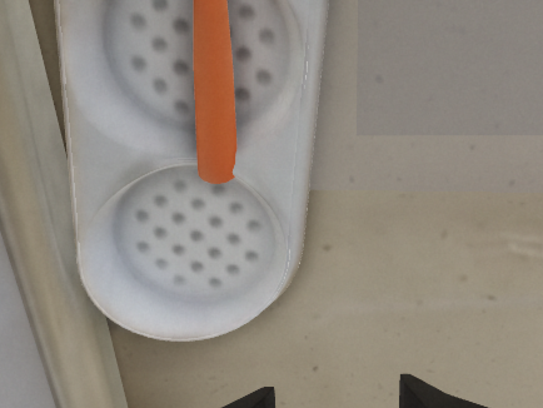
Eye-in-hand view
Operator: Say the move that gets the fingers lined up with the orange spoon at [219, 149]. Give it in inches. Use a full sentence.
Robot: The in-plane displacement between the gripper axis and the orange spoon at [219, 149] amounts to 2.1 inches to the left and 1.6 inches up.
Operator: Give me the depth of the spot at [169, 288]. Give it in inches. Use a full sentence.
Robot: From where the picture was taken, the spot at [169, 288] is about 13.4 inches away.
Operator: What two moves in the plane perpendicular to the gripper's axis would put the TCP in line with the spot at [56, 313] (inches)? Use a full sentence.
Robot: It's 5.1 inches to the left and 1.2 inches down in the gripper's frame.
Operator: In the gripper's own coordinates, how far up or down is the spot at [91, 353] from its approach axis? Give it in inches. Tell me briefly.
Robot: It's 2.6 inches down in the gripper's frame.
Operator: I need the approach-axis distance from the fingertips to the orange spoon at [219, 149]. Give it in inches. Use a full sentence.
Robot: Along the tool axis, the orange spoon at [219, 149] sits beyond the tool tip by 5.4 inches.
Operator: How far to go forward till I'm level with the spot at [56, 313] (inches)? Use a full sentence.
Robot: The fingertips would draw even with the spot at [56, 313] after a forward move of 5.0 inches.
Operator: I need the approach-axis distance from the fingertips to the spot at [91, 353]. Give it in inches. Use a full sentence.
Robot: In the gripper's forward direction, the gap from the tips to the spot at [91, 353] measures 6.3 inches.
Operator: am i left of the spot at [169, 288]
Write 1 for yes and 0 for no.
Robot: 0
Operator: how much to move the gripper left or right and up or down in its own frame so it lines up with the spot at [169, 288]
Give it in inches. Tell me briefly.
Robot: Move 3.5 inches to the left and 1.3 inches down.
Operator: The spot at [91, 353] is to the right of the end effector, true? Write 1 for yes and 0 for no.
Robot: 0
